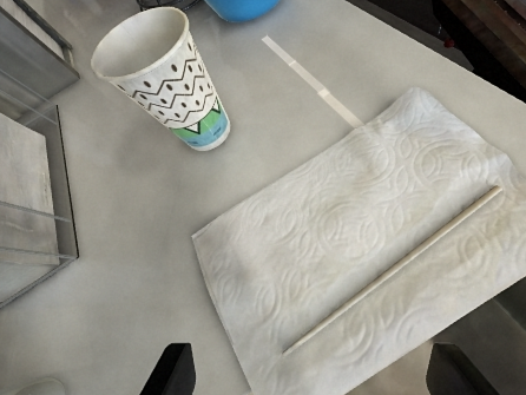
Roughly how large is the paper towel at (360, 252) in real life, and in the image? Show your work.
Real span ≈ 28.4 cm
Edges: (228, 337), (508, 158)
Apparent span = √((508 − 228)² + (337 − 158)²) = 332 px
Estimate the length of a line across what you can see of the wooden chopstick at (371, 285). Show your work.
Real span ≈ 22.2 cm
Edges: (283, 355), (499, 186)
Apparent span = √((499 − 283)² + (355 − 186)²) = 274 px
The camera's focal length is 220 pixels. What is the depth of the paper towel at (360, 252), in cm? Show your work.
Distance from the camera = focal length × real span / apparent span = 220 × 28.4 / 332 = 18.8 cm
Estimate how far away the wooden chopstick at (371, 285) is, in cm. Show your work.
Distance from the camera = focal length × real span / apparent span = 220 × 22.2 / 274 = 17.8 cm
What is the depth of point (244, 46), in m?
0.34
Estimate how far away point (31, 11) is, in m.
0.39
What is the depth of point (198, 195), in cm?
25.0
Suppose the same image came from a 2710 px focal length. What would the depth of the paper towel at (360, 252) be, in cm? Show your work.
Distance from the camera = focal length × real span / apparent span = 2710 × 28.4 / 332 = 231.8 cm
